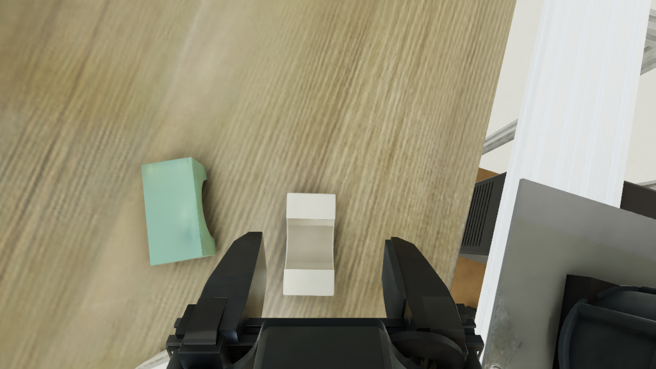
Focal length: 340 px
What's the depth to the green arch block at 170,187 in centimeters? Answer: Approx. 20.5 cm.
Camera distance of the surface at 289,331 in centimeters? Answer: Approx. 7.4 cm.
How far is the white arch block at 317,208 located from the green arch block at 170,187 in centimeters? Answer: Approx. 9.0 cm.
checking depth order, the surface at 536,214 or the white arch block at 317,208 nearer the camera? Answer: The white arch block at 317,208.
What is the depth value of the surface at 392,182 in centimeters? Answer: Approx. 24.3 cm.
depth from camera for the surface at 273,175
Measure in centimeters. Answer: Approx. 24.0 cm.
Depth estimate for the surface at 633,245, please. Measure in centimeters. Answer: Approx. 24.4 cm.
